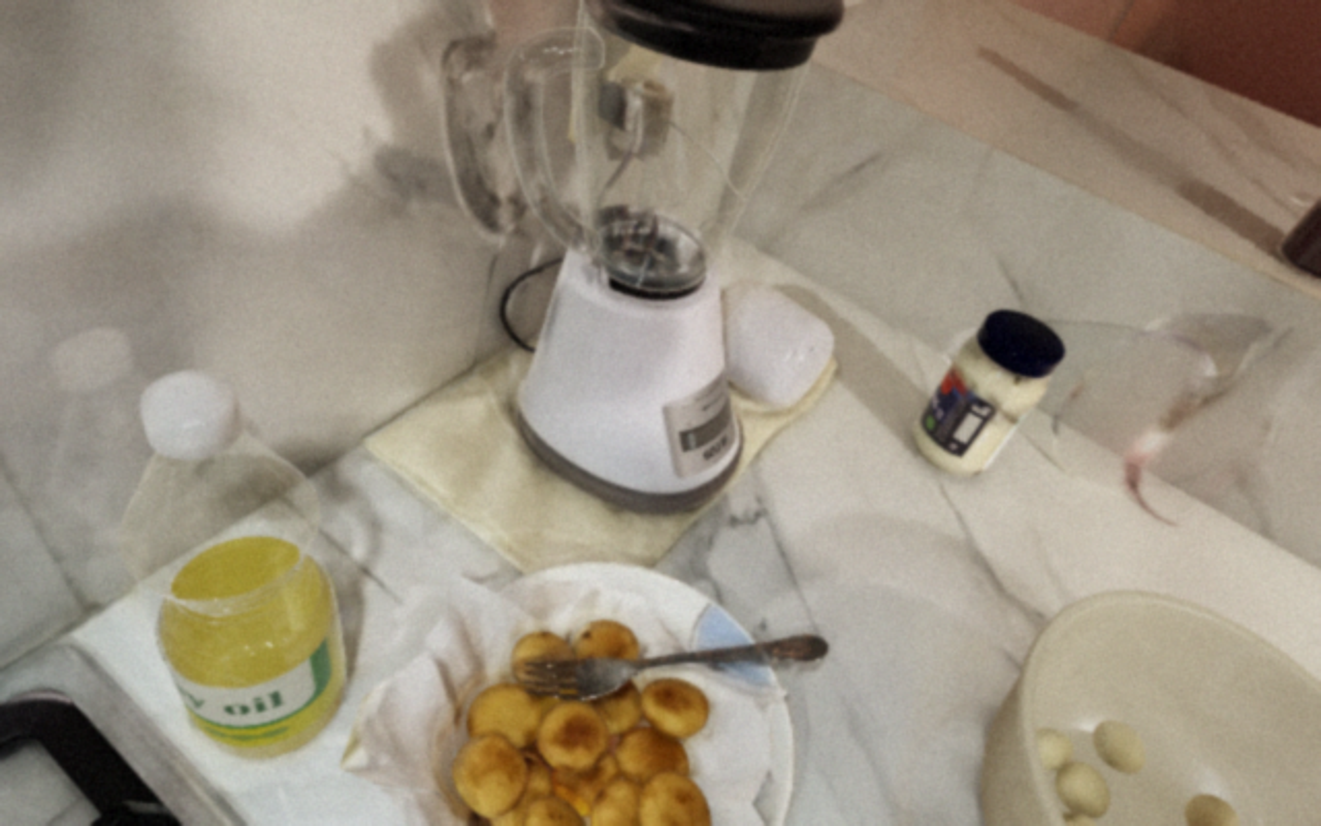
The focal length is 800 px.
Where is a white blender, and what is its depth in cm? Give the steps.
Location: (634, 422)
Endpoints: (526, 372), (728, 392)
Span in pixels = sqrt((728 - 526)^2 + (392 - 372)^2) = 203 px
True span: about 15.5 cm
Distance = focal length * true span / span in pixels = 800 * 15.5 / 203 = 61.1 cm
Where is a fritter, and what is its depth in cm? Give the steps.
Location: (661, 696)
Endpoints: (639, 707), (709, 707)
Span in pixels = 709 - 639 = 70 px
True span: about 4.3 cm
Distance = focal length * true span / span in pixels = 800 * 4.3 / 70 = 49.1 cm
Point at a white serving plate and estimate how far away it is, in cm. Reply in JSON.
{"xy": [665, 595], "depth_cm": 52.0}
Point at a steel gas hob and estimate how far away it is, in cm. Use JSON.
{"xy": [71, 674], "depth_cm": 44.3}
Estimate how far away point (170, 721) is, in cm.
44.2
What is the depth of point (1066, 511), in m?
0.713
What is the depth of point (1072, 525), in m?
0.701
